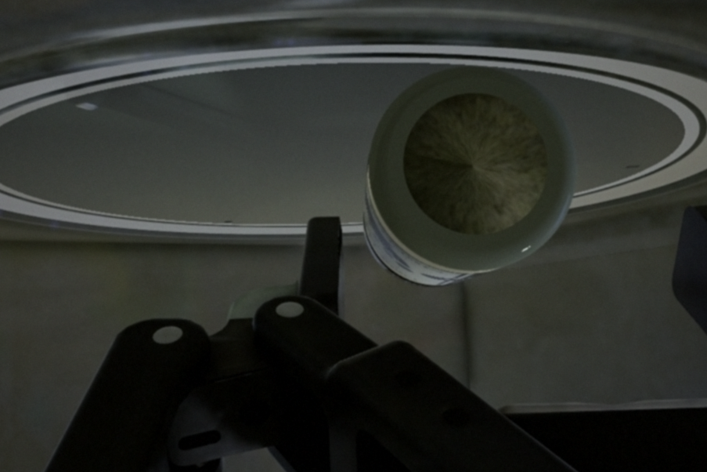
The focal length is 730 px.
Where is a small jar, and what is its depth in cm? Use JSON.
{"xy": [432, 190], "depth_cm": 15.2}
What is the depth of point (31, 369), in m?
0.369
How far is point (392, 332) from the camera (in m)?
0.463
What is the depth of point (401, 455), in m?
0.084
